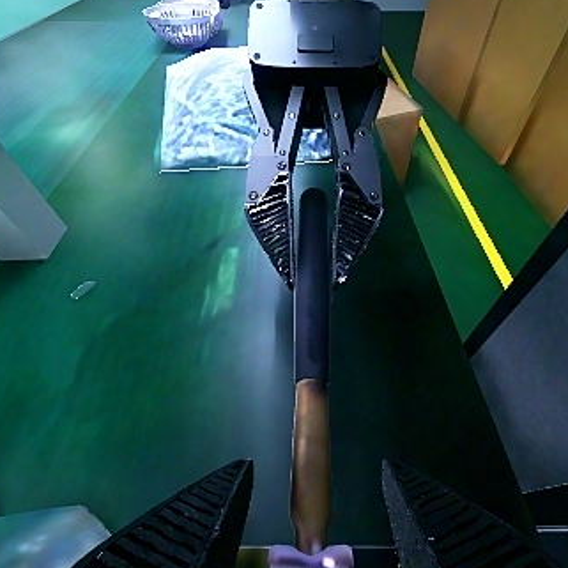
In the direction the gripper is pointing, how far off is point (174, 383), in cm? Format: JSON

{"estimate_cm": 10.1}

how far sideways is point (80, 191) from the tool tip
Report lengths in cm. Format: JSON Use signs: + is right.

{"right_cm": -26.2}

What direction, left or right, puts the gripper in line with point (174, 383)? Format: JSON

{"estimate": "left"}

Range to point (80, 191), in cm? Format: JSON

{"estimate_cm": 34.6}

